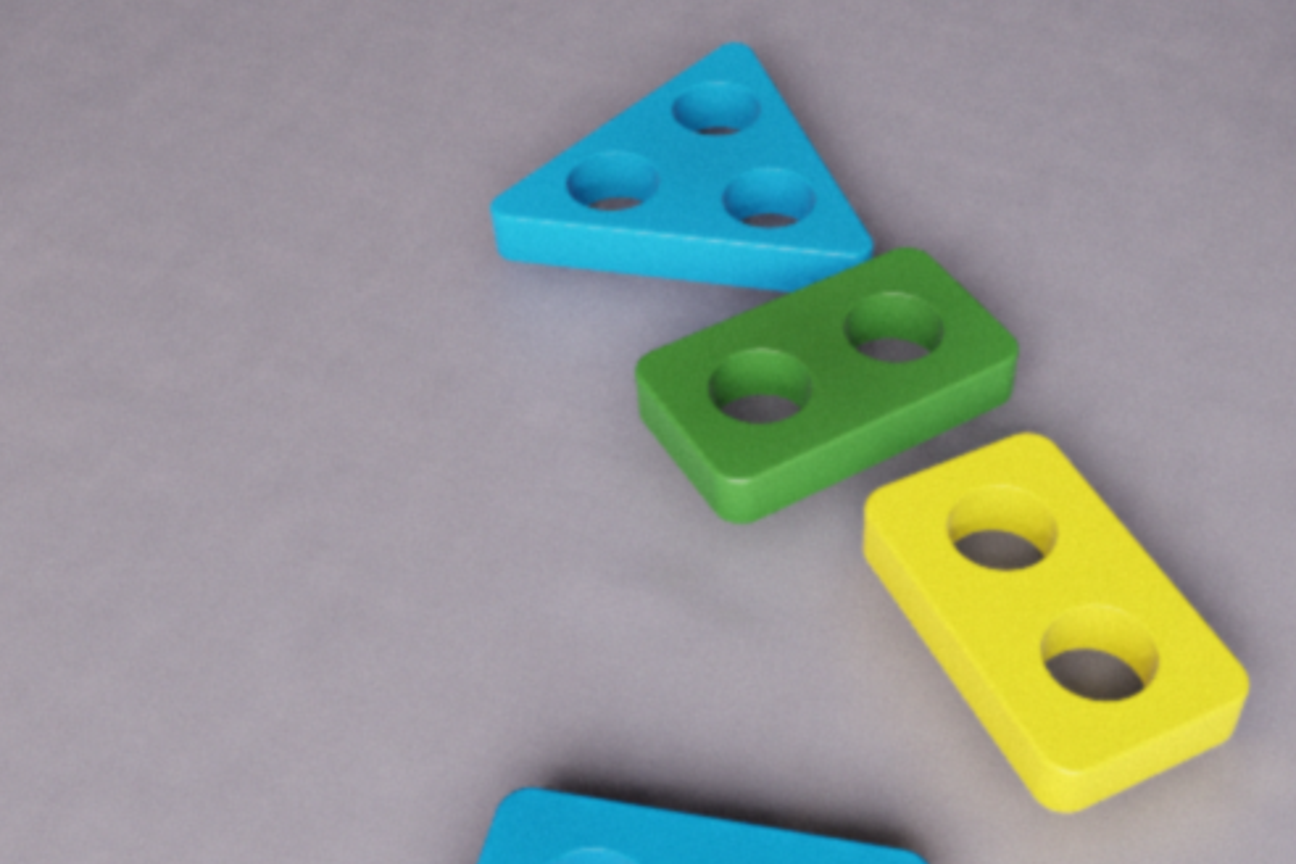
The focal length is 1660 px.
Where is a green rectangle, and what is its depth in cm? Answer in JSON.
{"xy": [852, 396], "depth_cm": 20.5}
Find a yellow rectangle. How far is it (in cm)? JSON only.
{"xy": [991, 644], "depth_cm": 18.1}
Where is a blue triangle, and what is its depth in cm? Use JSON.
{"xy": [654, 135], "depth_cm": 23.7}
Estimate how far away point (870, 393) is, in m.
0.205
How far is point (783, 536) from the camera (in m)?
0.201
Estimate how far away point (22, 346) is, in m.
0.219
